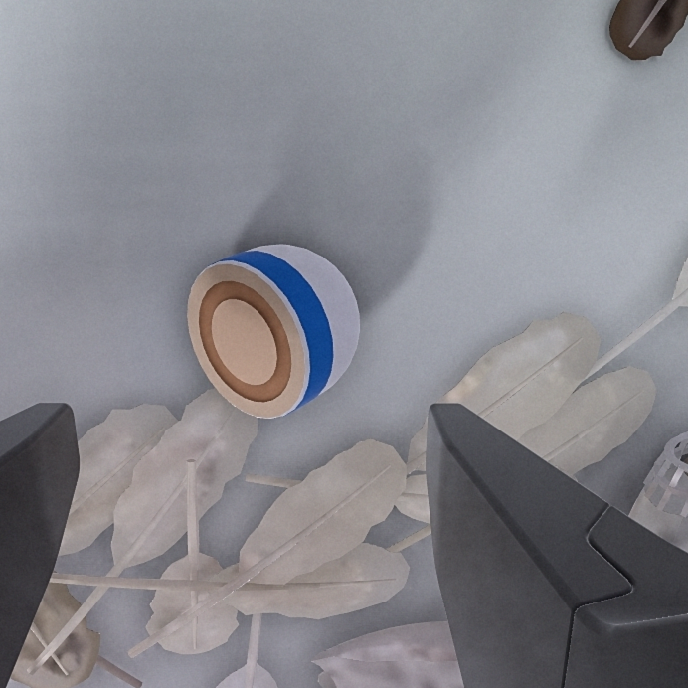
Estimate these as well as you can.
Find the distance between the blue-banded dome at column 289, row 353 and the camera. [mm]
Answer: About 133 mm.
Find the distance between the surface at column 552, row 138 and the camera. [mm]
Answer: About 159 mm.
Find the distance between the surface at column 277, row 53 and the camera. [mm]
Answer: About 144 mm.
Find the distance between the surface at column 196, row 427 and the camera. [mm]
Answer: About 155 mm.
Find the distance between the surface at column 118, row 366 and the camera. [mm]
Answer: About 154 mm.
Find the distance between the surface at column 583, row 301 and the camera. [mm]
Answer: About 171 mm.
